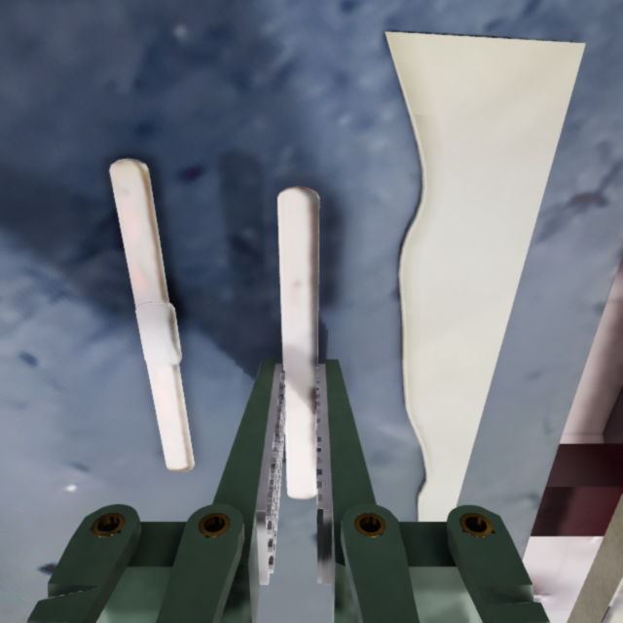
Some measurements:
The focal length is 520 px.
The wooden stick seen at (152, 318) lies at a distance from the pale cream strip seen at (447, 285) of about 9.9 cm.
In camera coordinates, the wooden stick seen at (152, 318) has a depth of 17.4 cm.
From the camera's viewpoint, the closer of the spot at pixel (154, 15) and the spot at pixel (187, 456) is the spot at pixel (154, 15).
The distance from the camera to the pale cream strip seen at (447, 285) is 17.0 cm.
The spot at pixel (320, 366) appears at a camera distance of 16.8 cm.
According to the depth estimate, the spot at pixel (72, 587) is 8.5 cm from the camera.
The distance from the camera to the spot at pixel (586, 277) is 17.0 cm.
